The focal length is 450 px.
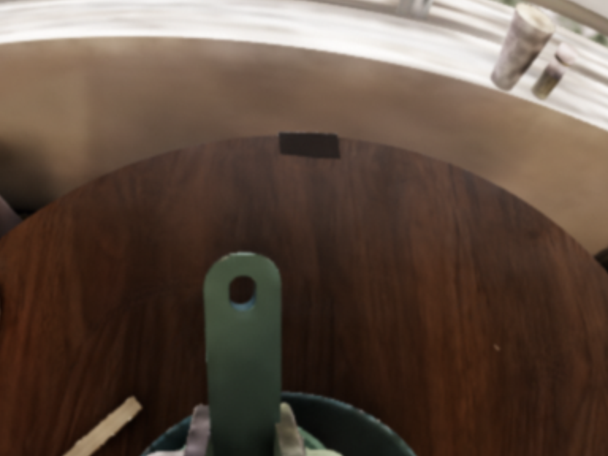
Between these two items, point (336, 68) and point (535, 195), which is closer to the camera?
point (336, 68)

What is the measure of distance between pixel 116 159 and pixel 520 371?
98.4cm

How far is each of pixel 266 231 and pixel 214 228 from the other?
3.8 centimetres

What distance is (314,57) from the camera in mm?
718

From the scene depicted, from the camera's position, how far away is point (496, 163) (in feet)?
2.969

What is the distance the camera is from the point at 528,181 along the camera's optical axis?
0.938 m

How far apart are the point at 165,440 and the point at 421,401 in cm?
17.4

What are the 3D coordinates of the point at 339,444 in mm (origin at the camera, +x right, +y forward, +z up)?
(23, 233, -121)

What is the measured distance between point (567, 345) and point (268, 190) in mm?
273

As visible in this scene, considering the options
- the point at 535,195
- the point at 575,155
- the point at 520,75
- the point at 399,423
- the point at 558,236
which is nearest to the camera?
the point at 399,423

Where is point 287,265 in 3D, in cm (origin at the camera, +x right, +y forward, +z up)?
(-1.2, 31.5, -2.6)

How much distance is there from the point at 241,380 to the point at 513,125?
2.733ft

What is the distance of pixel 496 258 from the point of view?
341 millimetres

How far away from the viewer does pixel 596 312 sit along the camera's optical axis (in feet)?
1.091

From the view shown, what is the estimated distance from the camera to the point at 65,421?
9.57 inches

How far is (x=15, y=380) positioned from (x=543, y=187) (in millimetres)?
1053

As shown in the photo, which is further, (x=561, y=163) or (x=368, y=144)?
(x=561, y=163)

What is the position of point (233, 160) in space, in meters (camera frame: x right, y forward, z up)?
(-0.055, 0.351, 0.054)

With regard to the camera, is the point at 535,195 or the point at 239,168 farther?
the point at 535,195

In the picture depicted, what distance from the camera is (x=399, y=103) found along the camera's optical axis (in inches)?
31.27

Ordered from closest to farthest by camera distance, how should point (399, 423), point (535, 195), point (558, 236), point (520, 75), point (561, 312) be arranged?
point (399, 423)
point (561, 312)
point (558, 236)
point (520, 75)
point (535, 195)

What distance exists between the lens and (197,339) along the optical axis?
0.282 metres

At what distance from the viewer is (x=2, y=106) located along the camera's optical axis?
0.824 meters
